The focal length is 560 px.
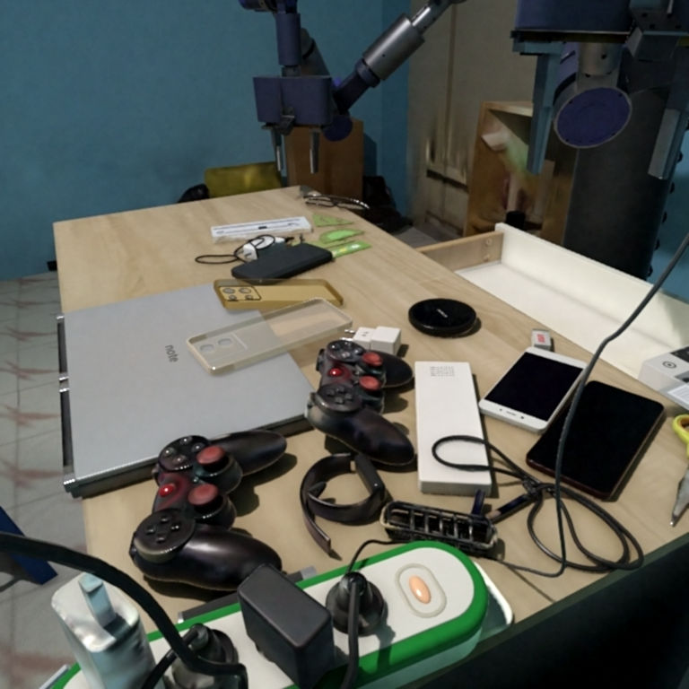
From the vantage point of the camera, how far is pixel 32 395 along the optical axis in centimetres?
193.8

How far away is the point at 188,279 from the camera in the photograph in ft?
2.90

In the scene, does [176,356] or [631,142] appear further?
[631,142]

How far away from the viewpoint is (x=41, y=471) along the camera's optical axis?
1.61 m

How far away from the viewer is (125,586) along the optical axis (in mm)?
199

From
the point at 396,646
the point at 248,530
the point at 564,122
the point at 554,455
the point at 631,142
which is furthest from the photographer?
the point at 631,142

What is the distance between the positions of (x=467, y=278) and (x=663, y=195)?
349 mm

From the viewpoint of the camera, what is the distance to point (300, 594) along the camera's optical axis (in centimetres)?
31.0

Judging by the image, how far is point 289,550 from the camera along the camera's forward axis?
1.409 feet

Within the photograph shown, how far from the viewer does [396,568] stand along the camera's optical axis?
0.37 meters

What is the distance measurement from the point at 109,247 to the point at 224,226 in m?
0.21

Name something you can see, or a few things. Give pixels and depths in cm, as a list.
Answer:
- black game controller [194, 534]: 39.8 cm
- black power adapter [269, 601]: 30.6 cm
- clear phone case [252, 334]: 67.4 cm

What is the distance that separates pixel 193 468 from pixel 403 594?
195mm

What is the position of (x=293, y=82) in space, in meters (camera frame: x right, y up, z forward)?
(-0.096, 0.495, 1.065)

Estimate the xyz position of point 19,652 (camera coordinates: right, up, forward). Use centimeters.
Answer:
(-66.0, -62.5, 114.5)

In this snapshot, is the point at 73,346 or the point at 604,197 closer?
the point at 73,346

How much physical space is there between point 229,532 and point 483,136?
2.03 m

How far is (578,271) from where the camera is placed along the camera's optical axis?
37.87 inches
